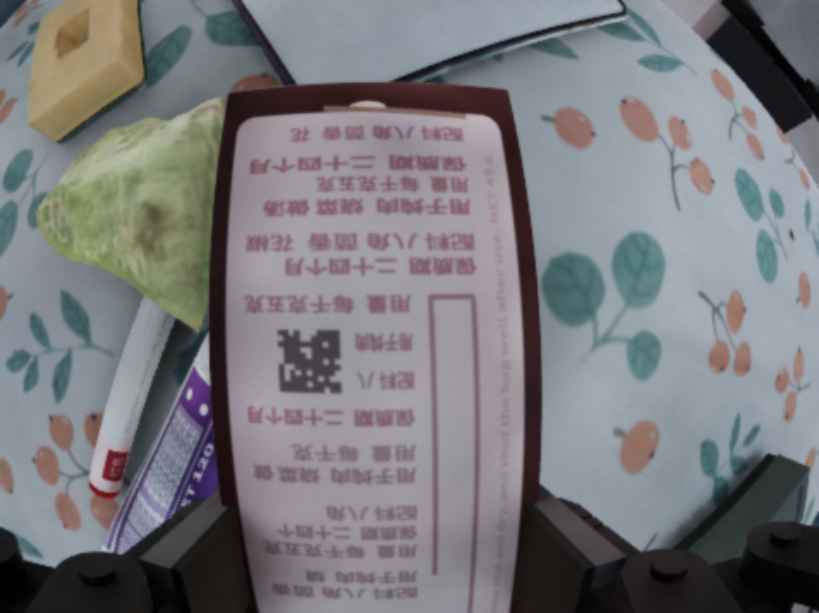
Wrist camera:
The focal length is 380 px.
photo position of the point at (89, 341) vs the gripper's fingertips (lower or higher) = Higher
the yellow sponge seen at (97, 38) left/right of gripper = Left
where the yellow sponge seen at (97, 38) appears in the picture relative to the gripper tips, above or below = Above
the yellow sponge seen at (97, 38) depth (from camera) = 128 millimetres
